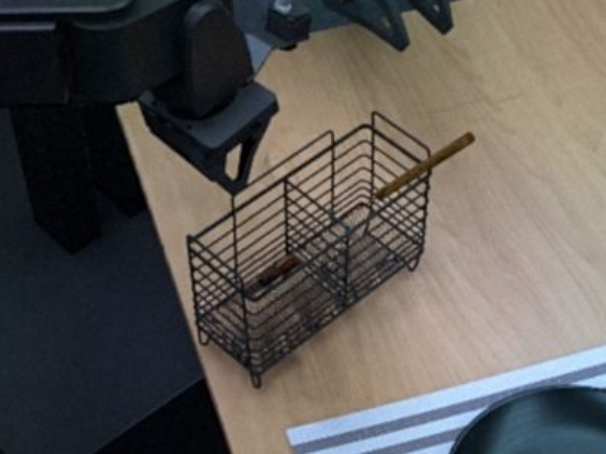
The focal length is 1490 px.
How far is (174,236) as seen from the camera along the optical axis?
1.349m

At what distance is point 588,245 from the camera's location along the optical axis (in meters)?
1.327

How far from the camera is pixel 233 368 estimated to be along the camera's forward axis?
1243 mm

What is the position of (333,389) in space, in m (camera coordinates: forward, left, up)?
(1.225, -0.025, -0.134)

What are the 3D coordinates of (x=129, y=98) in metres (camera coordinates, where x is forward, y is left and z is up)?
(0.991, 0.115, 0.085)

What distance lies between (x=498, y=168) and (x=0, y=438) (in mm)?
669

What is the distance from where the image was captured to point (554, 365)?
1232mm

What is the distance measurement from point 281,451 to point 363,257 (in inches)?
7.70

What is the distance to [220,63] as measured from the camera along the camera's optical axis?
3.355ft

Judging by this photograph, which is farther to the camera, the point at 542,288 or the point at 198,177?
the point at 198,177

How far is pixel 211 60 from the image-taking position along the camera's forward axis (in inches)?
39.95

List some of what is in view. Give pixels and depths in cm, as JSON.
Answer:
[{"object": "knife", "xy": [452, 150], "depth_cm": 118.7}, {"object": "black wire utensil basket", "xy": [257, 374], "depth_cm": 119.9}]

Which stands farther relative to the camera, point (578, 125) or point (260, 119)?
point (578, 125)

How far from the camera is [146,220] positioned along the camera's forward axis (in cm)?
191.5

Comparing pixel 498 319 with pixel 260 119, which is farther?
pixel 498 319

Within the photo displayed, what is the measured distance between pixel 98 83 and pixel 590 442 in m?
0.485

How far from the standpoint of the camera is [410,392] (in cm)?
122.1

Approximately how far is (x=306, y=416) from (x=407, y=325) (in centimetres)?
12.7
